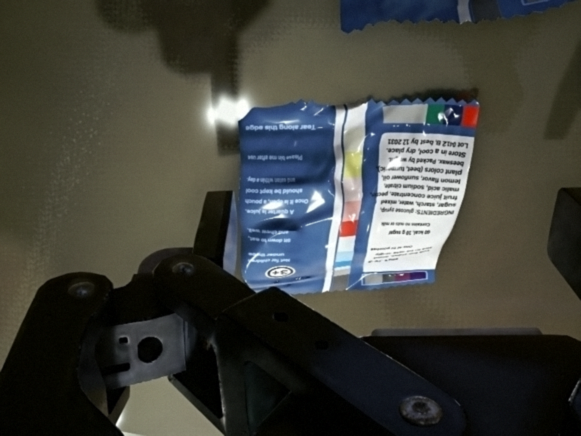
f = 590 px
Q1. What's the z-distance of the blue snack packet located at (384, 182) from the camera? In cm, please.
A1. about 17.0 centimeters

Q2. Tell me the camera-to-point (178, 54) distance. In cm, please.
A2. about 14.9 centimeters

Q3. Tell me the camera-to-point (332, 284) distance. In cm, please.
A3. about 21.2 centimeters

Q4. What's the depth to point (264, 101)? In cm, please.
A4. about 16.0 centimeters

